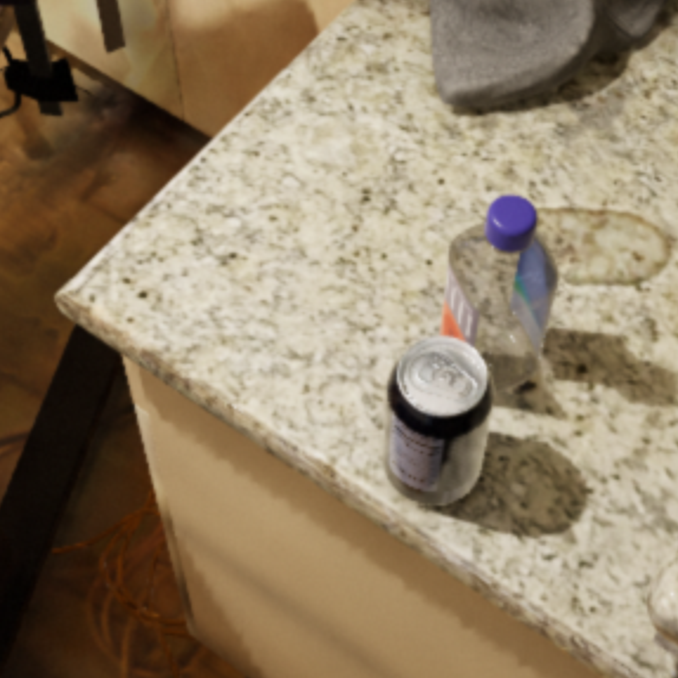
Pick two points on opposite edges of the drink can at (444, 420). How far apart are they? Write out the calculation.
Real size ≈ 6.3 cm
Edge pixels: (385, 417), (488, 423)
Size in pixels = √((488 - 385)² + (423 - 417)²) = 103 px
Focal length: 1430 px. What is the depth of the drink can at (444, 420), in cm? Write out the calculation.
Depth = focal length × real size / size in pixels = 1430 × 6.3 / 103 = 87.5 cm
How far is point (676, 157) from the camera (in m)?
1.120
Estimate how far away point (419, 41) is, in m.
1.183
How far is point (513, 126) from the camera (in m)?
1.132
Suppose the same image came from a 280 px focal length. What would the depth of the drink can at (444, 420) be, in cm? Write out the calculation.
Depth = focal length × real size / size in pixels = 280 × 6.3 / 103 = 17.1 cm
